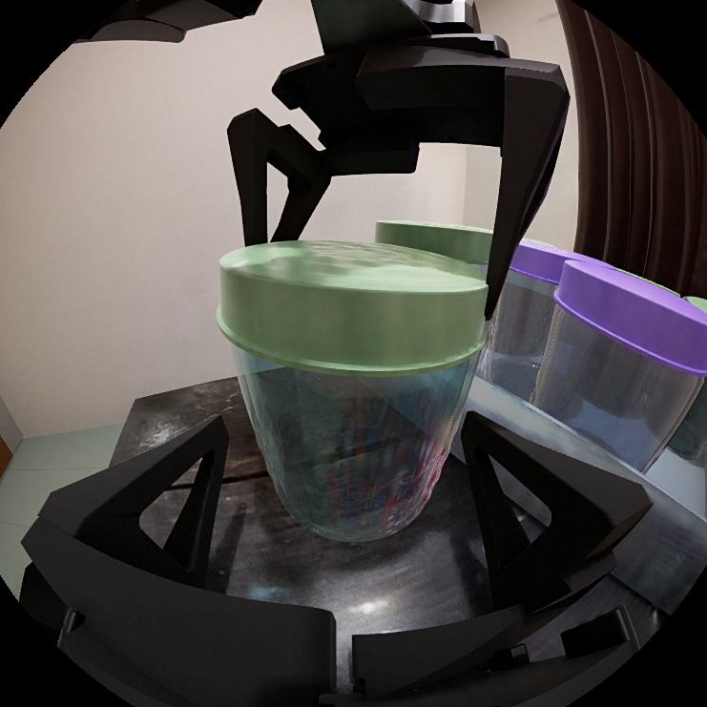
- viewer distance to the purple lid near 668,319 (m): 0.053
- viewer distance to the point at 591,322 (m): 0.082
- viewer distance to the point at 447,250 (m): 0.145
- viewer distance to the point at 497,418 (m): 0.128
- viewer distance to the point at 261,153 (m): 0.096
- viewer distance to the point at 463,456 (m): 0.156
